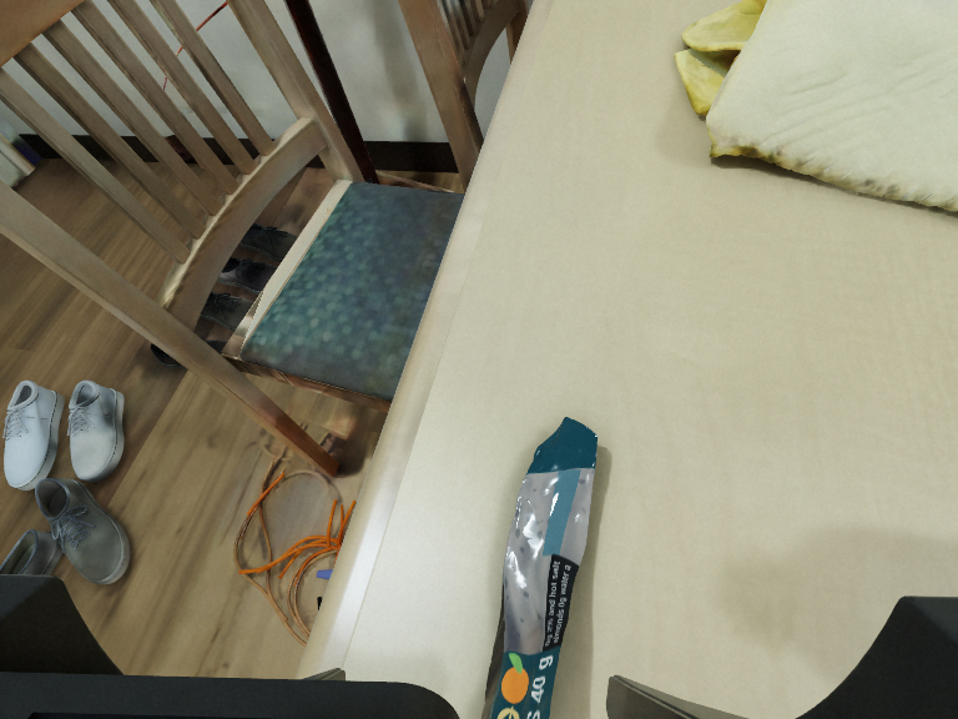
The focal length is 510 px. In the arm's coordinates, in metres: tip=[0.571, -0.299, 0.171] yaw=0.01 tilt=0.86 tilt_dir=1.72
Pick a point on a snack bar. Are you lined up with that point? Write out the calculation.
Snack bar: at (535, 650)
Spot straight below the gripper: (503, 682)
Gap right in the image ≈ 0.013 m
Gap up in the image ≈ 0.010 m
Image right, in the arm's axes = (cos(yaw), sin(yaw)) = (cos(0.01), sin(0.01)) = (1.000, 0.010)
Image up, in the arm's axes = (-sin(yaw), cos(yaw)) = (-0.010, 1.000)
Move = gap right × image right + gap up × image up = 0.013 × (1.000, 0.010) + 0.010 × (-0.010, 1.000) = (0.013, 0.010) m
Goal = tip + move = (0.571, -0.299) + (0.013, 0.010) = (0.584, -0.289) m
Distance to move = √(0.013² + 0.010²) = 0.016 m
Lined up (within 0.02 m)? 0.016 < 0.02, so yes
